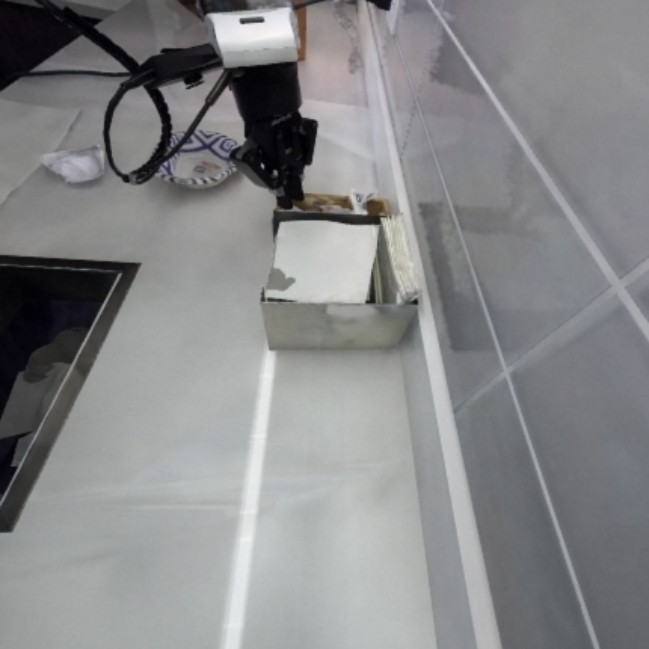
Between pixel [643, 605] and pixel [227, 438], how much farther out is the latter?
That's about 25.7 centimeters.
What's the depth to the napkin box seen at [329, 320]?
37.0 centimeters or so.
Which sits further from the lens, pixel [246, 393] or pixel [396, 550]?
Pixel [246, 393], I'd say.
Say how far pixel [396, 550] is from the napkin box seen at [329, 320].
22.4 centimeters or so.
From the camera, how far is pixel [32, 542]?
35.0 centimeters.
What is the Euclidean distance between pixel [56, 541] and pixel [643, 605]?
Just about 40.8 centimeters.
